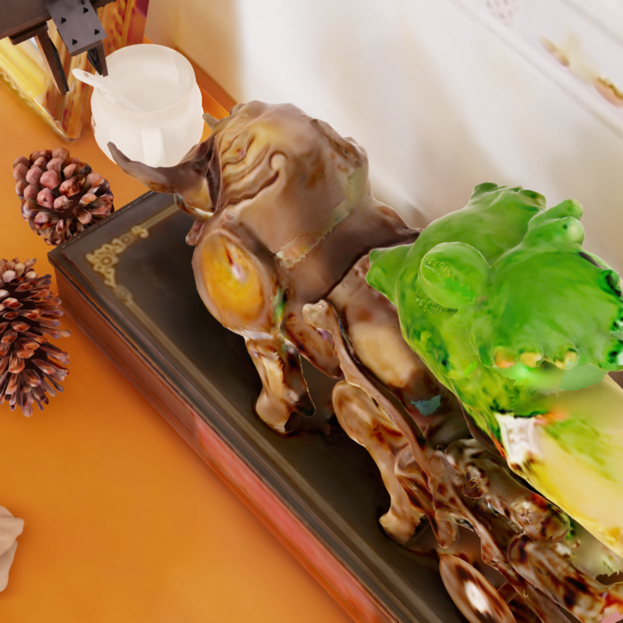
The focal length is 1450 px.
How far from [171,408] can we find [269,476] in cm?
11.1

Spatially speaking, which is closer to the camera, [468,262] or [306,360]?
[468,262]

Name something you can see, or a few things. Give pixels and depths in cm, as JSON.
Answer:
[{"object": "brown pine cone", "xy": [30, 360], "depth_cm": 99.9}, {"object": "white spoon", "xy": [76, 73], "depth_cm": 109.1}]

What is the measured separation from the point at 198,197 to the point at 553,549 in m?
0.330

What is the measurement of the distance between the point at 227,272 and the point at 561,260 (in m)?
0.246

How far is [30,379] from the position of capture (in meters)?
0.988

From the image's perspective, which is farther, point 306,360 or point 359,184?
point 306,360

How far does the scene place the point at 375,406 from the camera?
0.879 metres

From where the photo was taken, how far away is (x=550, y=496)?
2.522 ft

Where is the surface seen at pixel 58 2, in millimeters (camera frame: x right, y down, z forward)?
(-165, -202, 947)

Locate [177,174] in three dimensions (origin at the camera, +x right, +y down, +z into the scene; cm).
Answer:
(-8.8, -9.0, 95.7)

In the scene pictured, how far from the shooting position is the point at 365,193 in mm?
912

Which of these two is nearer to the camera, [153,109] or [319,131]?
[319,131]

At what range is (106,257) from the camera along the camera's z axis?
1.030 m

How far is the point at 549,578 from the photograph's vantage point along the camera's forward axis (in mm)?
793

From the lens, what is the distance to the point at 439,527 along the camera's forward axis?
87.0 centimetres

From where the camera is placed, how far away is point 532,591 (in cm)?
80.9

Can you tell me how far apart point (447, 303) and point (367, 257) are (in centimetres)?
13.1
